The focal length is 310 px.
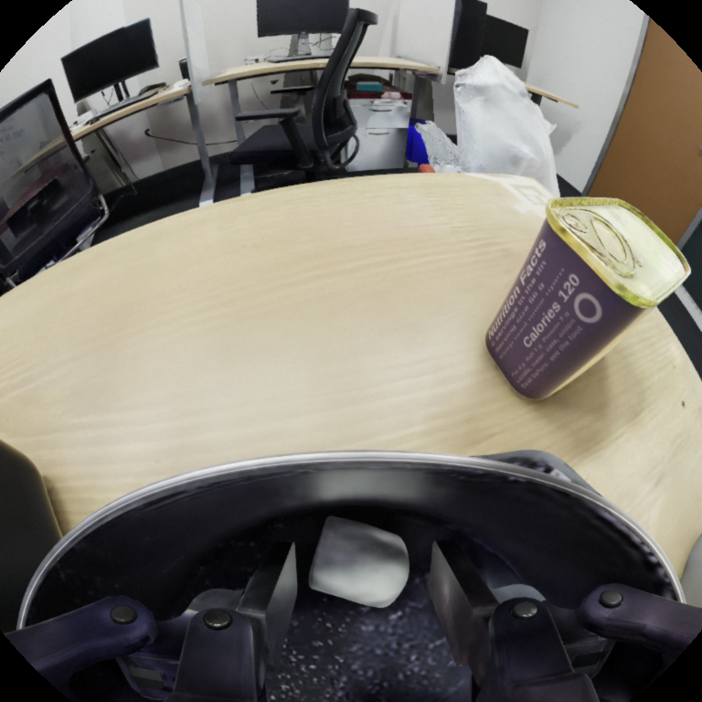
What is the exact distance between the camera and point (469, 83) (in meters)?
0.36

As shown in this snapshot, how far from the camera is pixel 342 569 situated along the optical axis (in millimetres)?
77

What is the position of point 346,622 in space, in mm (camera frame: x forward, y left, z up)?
(83, 2, -101)

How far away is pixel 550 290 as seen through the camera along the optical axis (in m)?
0.10

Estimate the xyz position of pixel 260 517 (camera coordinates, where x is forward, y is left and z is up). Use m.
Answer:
(0.094, 0.032, -0.059)

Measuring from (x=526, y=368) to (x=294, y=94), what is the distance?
5.509 feet

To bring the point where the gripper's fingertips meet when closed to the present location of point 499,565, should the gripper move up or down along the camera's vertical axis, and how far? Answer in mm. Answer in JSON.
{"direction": "down", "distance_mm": 17}

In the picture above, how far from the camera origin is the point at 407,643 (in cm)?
7.8

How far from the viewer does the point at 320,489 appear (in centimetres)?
6.7

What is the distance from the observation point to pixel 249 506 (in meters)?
0.07

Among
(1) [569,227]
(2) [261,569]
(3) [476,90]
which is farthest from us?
(3) [476,90]

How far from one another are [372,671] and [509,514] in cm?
8.5

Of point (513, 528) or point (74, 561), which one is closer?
point (74, 561)

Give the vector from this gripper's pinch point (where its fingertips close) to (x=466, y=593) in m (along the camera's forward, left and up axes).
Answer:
(-0.031, -0.021, 0.015)

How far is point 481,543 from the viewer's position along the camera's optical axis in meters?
0.10

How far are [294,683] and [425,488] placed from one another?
0.10 metres

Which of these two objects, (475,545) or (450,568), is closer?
(450,568)

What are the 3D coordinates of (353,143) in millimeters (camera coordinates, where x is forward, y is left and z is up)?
(1573, -14, 1246)

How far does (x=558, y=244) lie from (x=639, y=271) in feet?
0.12

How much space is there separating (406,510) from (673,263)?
0.554 feet

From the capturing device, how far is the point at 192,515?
5.7 cm

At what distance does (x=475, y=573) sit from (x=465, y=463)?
1.57 inches

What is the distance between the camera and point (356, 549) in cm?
8.1

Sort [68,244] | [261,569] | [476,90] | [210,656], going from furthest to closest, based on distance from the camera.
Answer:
[68,244]
[476,90]
[261,569]
[210,656]

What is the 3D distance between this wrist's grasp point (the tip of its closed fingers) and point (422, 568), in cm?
3.0

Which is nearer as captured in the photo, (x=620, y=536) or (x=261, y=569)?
(x=620, y=536)

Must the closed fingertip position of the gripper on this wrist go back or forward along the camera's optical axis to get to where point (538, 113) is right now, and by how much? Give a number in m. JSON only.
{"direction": "forward", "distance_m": 0.285}
